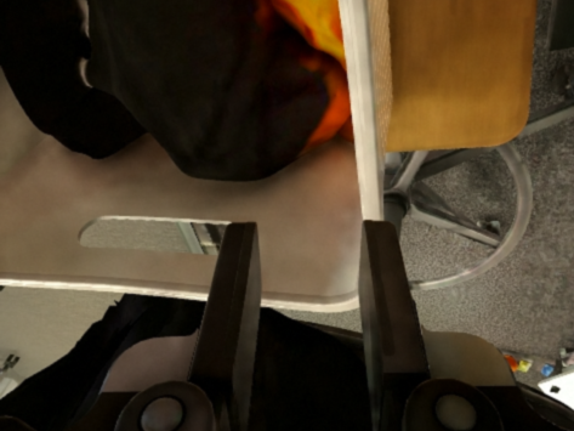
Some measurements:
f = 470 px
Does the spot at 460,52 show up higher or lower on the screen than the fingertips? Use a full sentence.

The spot at 460,52 is higher in the picture.

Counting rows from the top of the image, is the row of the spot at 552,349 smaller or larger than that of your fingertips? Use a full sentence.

The row number is larger for the spot at 552,349.

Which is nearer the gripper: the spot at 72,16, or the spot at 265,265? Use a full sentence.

Comparing the spot at 72,16 with the spot at 265,265, the fingertips are nearer to the spot at 265,265.

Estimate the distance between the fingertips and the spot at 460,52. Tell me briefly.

Distance from the fingertips to the spot at 460,52: 0.242 metres.

